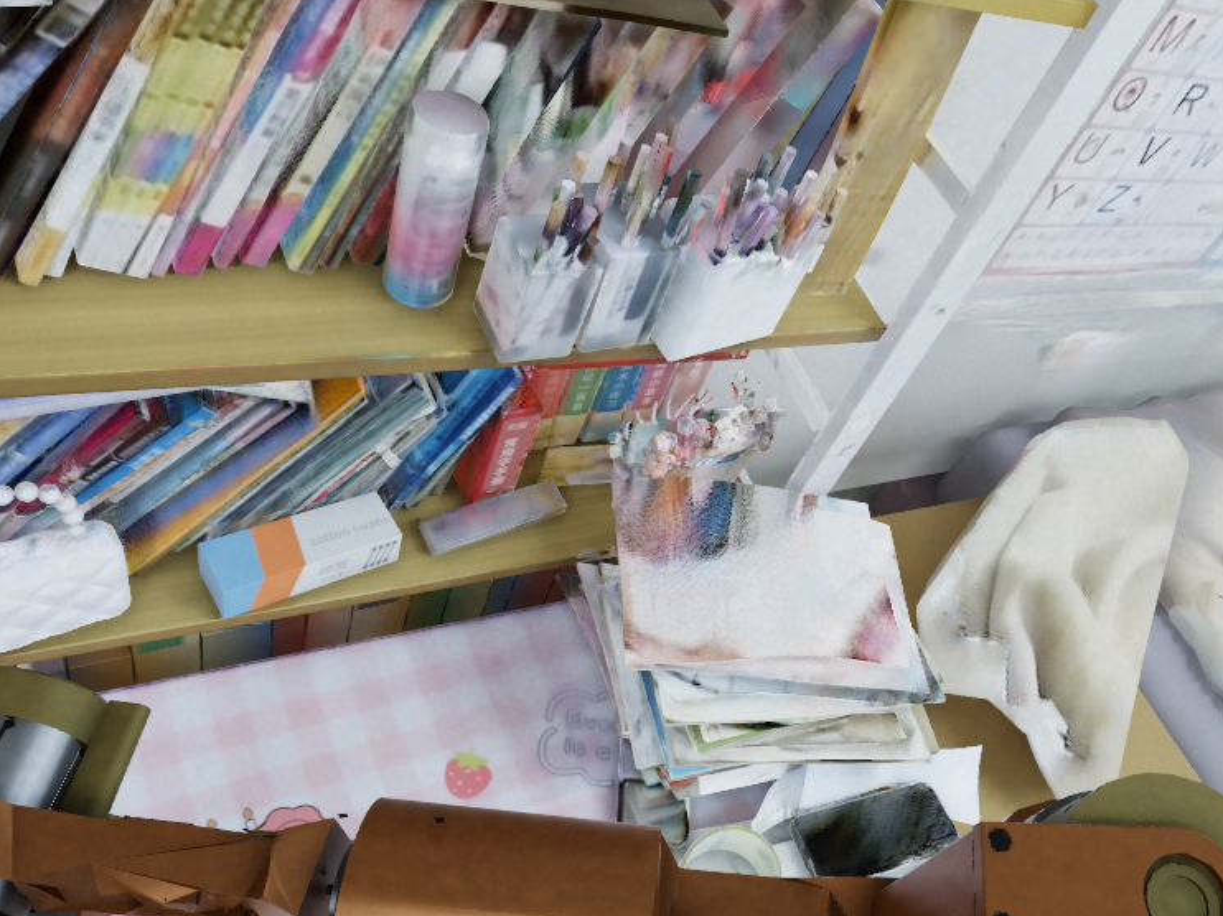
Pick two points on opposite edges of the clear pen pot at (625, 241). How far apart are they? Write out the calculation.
Real size ~ 15.7 cm
Edge pixels: (624, 345), (678, 118)
Size in the image = sqrt((678 - 624)**2 + (345 - 118)**2) = 233 px
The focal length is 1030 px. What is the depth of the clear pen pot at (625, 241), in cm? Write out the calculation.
Distance = focal length * real size / size in the image = 1030 * 15.7 / 233 = 69.4 cm
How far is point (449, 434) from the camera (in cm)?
85.5
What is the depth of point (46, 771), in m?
0.330
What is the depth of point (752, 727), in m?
0.825
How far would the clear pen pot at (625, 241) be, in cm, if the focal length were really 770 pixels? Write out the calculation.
Distance = focal length * real size / size in the image = 770 * 15.7 / 233 = 51.9 cm
